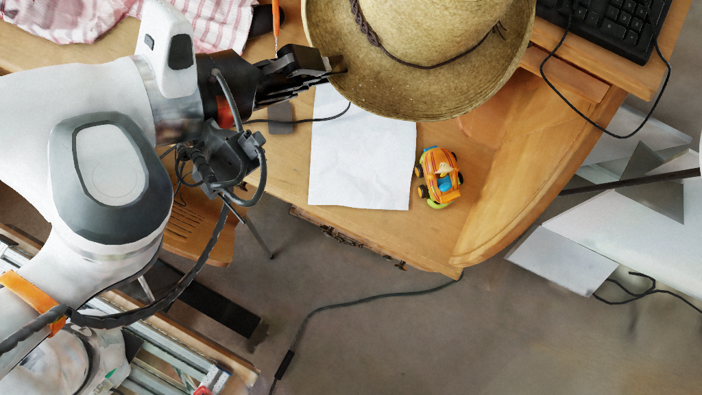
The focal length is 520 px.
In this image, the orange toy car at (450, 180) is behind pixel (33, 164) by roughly 676 mm.
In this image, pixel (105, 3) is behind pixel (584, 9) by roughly 308 mm.
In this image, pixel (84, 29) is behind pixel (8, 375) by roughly 389 mm.
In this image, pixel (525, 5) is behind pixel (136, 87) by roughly 184 mm.
